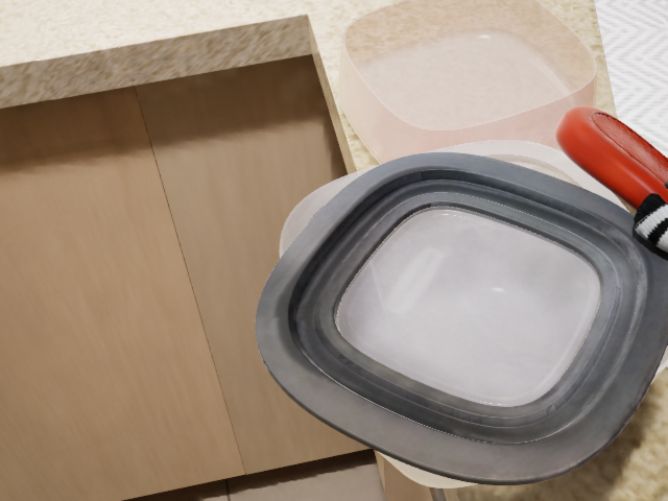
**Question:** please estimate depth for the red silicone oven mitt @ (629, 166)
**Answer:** Its depth is about 450 millimeters.

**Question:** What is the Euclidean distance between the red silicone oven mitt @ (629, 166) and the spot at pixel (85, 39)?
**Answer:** approx 462 millimeters

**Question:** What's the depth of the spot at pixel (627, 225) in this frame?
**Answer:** Approximately 443 millimeters.

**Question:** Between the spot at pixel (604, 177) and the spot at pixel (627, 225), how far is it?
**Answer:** The distance is about 28 millimeters.

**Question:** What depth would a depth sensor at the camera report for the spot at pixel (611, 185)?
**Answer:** Roughly 454 millimeters from the viewpoint.

